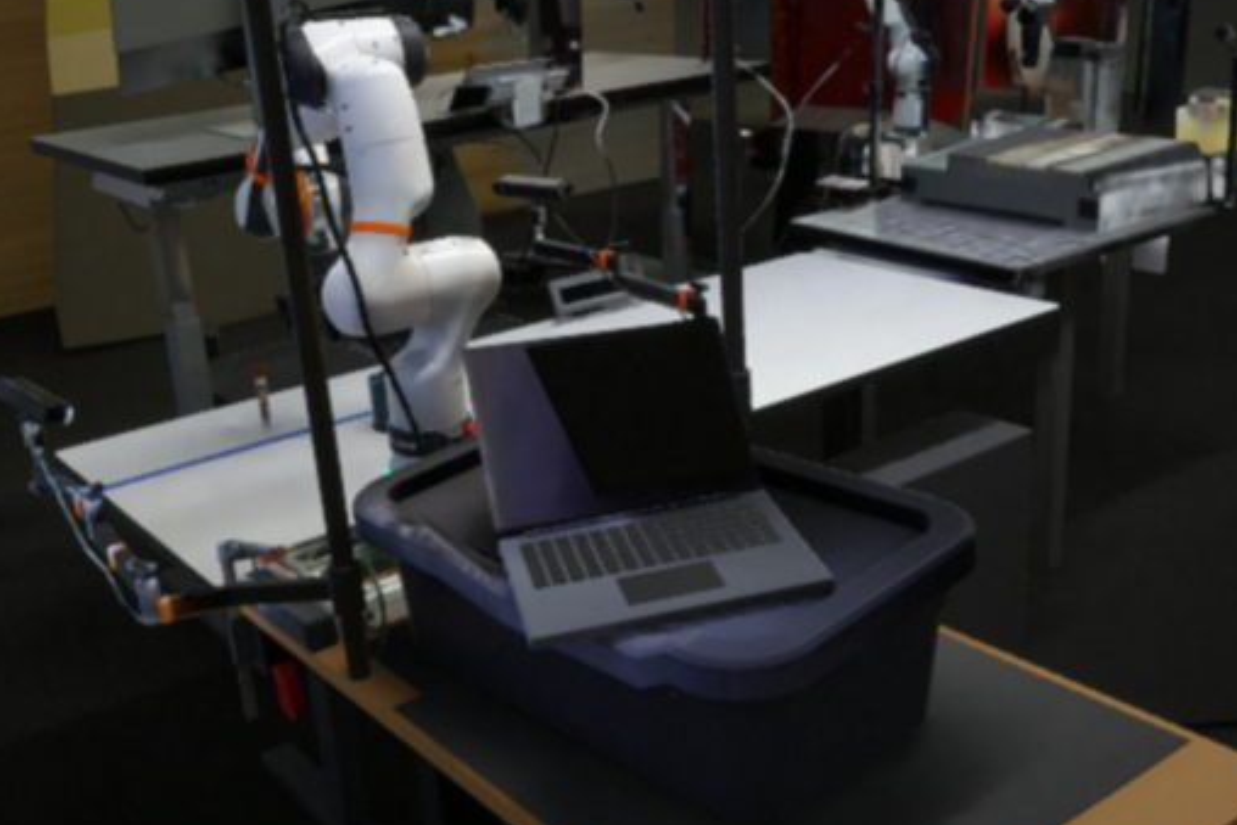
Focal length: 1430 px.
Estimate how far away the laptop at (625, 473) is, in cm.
161.3
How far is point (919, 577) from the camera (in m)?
1.38
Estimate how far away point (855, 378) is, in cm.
266.9
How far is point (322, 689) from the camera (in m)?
2.57
